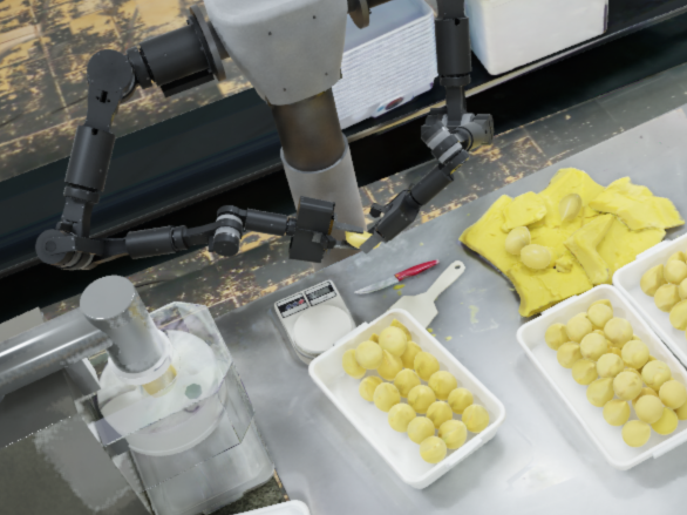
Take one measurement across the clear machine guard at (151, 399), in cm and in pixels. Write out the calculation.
Actual span ≈ 28.9 cm
Opposite edges: (96, 427), (233, 359)
Apparent span = √((233 - 96)² + (427 - 359)²) = 153 px
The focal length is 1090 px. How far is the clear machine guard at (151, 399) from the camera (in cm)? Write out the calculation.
Depth = focal length × actual span / apparent span = 1090 × 28.9 / 153 = 205.9 cm
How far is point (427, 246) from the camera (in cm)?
269.9
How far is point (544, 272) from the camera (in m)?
2.566
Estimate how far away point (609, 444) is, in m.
2.322
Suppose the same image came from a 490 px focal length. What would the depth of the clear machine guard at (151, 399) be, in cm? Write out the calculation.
Depth = focal length × actual span / apparent span = 490 × 28.9 / 153 = 92.6 cm
